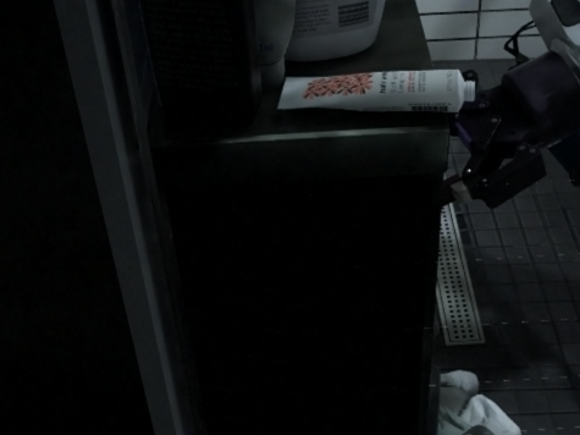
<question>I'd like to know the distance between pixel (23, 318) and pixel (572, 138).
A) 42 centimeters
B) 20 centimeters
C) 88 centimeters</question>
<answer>C</answer>
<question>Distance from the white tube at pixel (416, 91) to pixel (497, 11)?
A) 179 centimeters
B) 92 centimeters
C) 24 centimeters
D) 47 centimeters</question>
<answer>A</answer>
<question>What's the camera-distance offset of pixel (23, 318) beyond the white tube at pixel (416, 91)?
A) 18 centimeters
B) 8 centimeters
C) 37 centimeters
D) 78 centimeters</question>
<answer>D</answer>
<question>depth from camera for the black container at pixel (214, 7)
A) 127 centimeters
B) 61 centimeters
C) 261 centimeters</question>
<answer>B</answer>
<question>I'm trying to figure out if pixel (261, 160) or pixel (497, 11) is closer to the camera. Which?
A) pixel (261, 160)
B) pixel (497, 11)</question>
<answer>A</answer>
